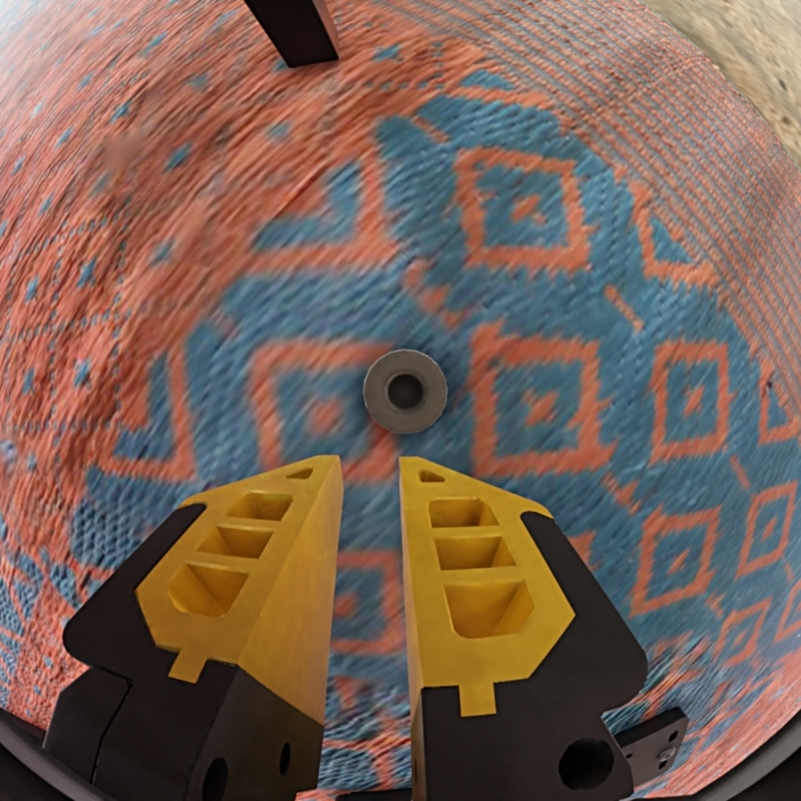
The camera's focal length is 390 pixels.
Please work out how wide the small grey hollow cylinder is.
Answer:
approximately 0.023 m
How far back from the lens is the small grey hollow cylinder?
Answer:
approximately 0.116 m
